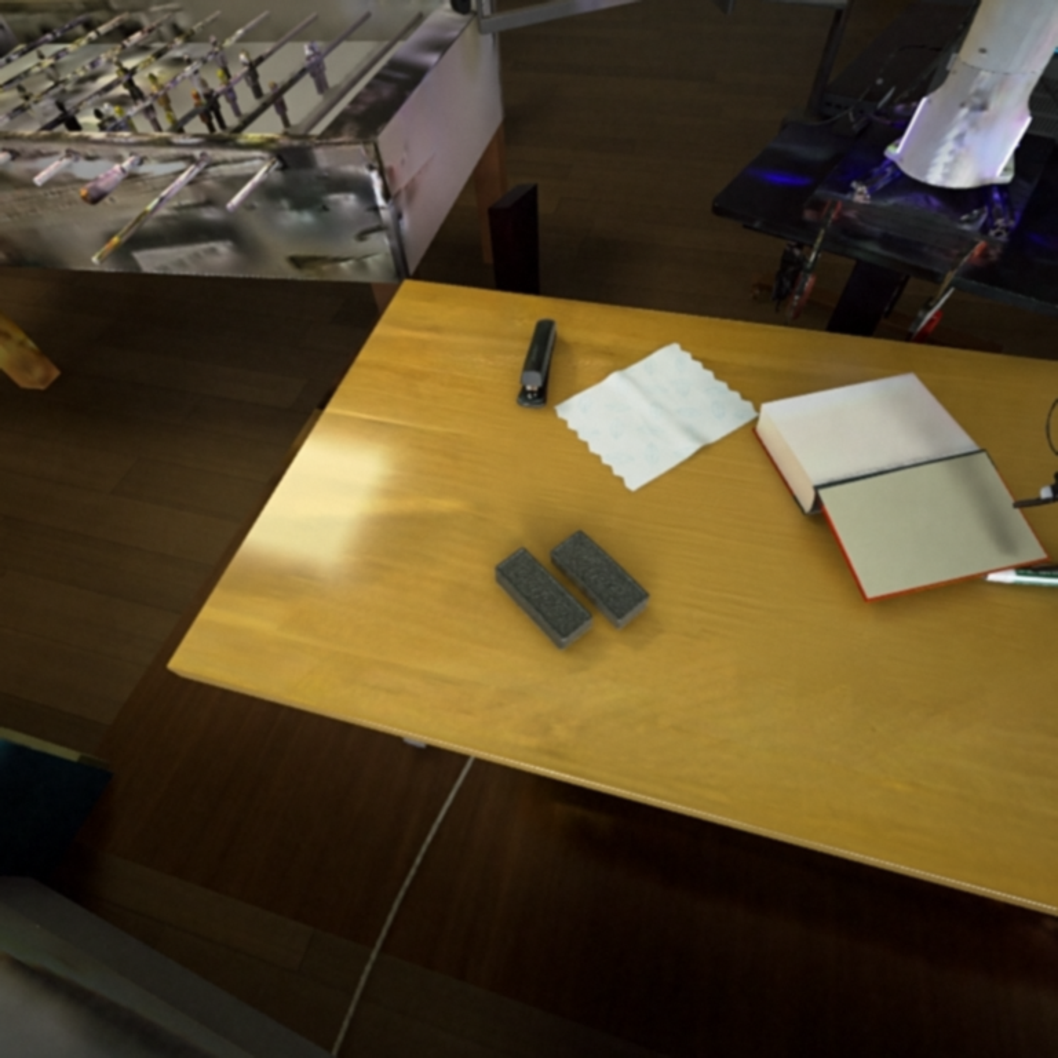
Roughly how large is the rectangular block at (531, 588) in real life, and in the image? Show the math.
Actual span ~ 12.7 cm
Edges: (504, 560), (579, 636)
Span in pixels = sqrt((579 - 504)**2 + (636 - 560)**2) = 107 px
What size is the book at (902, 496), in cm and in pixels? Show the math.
Actual span ~ 29.4 cm
Edges: (838, 388), (954, 582)
Span in pixels = sqrt((954 - 838)**2 + (582 - 388)**2) = 226 px
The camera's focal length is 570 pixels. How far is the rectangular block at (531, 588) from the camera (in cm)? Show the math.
Depth = focal length * actual span / span in pixels = 570 * 12.7 / 107 = 67.7 cm
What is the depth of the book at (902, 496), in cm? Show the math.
Depth = focal length * actual span / span in pixels = 570 * 29.4 / 226 = 74.2 cm
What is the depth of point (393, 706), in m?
0.631
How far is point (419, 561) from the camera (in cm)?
72.9
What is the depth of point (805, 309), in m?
2.120
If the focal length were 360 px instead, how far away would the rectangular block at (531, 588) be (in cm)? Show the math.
Depth = focal length * actual span / span in pixels = 360 * 12.7 / 107 = 42.7 cm
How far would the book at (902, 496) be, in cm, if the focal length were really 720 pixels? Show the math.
Depth = focal length * actual span / span in pixels = 720 * 29.4 / 226 = 93.7 cm
